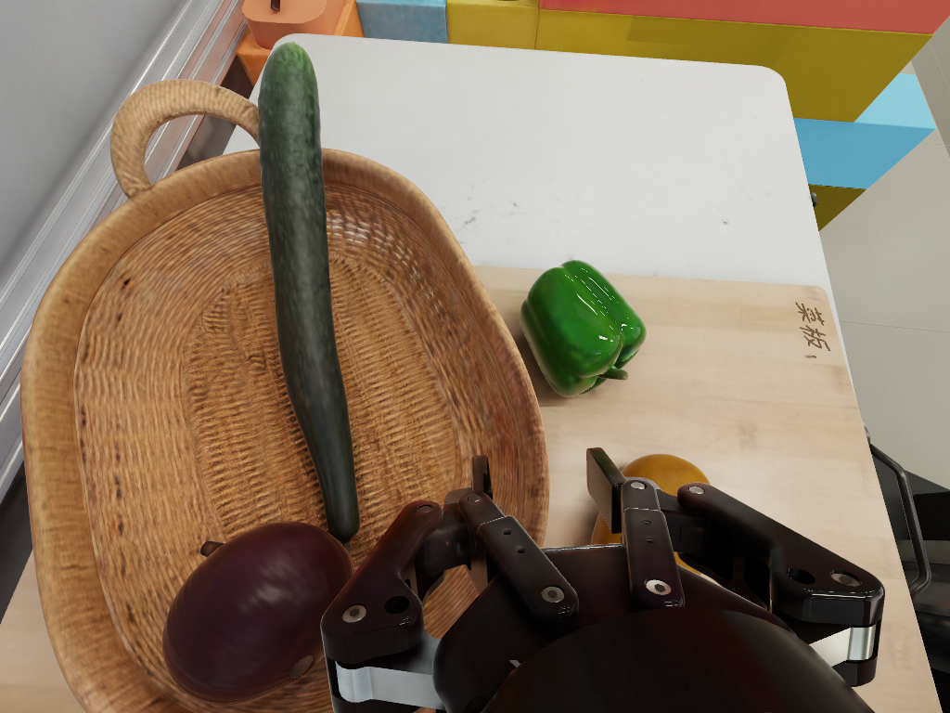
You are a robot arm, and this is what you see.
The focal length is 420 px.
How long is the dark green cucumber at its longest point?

0.318 m

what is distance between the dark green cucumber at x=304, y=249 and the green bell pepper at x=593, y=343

0.192 m

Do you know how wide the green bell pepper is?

0.071 m

